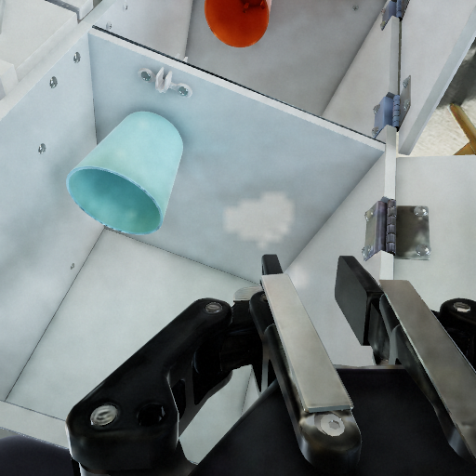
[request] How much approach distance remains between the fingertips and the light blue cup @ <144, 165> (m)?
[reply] 0.121 m
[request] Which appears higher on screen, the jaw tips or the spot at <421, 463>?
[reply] The jaw tips
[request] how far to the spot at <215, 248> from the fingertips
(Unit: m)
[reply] 0.303 m
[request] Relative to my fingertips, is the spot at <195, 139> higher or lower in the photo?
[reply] Higher
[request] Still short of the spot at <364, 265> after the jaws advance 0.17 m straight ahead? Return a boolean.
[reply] False
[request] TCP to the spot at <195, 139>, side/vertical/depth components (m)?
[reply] Left 0.069 m, then up 0.041 m, then forward 0.185 m
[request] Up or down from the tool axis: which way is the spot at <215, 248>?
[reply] Down
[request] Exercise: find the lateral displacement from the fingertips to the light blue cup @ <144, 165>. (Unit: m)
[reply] Left 0.100 m
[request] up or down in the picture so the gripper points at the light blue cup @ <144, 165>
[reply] Up
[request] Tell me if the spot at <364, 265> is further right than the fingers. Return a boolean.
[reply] True
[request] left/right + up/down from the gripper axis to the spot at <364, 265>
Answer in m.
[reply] Right 0.053 m, then down 0.029 m
